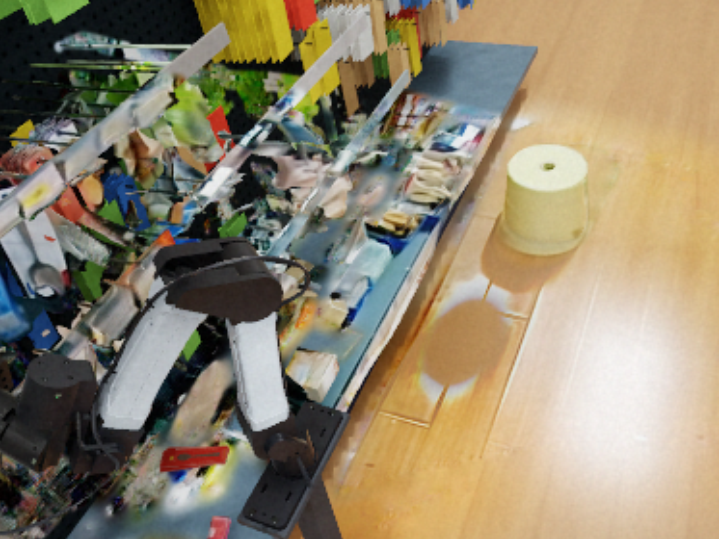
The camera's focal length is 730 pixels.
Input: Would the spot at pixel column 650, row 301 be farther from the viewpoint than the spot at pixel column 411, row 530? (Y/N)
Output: Y.
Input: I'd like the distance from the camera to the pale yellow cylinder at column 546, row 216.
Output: Approx. 2.21 m.
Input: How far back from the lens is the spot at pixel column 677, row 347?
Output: Approx. 1.91 m.
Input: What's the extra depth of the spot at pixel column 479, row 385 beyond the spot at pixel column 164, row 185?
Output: Approx. 0.58 m.
